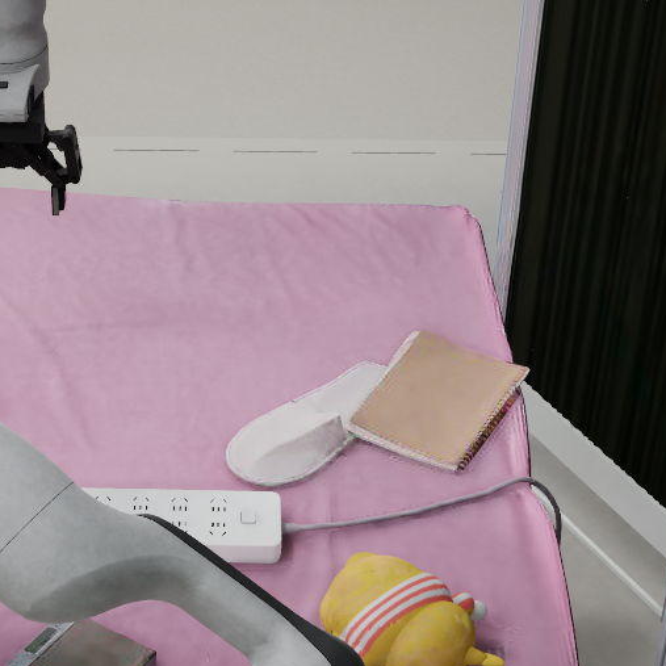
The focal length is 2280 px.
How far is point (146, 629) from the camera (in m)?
2.387
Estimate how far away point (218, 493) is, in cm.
252.4
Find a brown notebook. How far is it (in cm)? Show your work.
Location: (411, 405)
Endpoints: (380, 378), (497, 424)
Size in the image = √((497 - 380)² + (424 - 378)²) = 126 px
Real size ≈ 15.4 cm
Distance = focal length · real size / size in the image = 2280 · 15.4 / 126 = 278.7 cm
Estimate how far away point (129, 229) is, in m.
2.979
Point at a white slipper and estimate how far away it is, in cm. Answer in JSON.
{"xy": [276, 447], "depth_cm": 260.1}
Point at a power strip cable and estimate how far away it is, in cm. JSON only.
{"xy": [372, 520], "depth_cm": 253.2}
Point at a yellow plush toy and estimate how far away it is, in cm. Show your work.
Location: (376, 610)
Endpoints: (329, 586), (479, 665)
Size in the image = √((479 - 329)² + (665 - 586)²) = 170 px
Real size ≈ 17.4 cm
Distance = focal length · real size / size in the image = 2280 · 17.4 / 170 = 233.4 cm
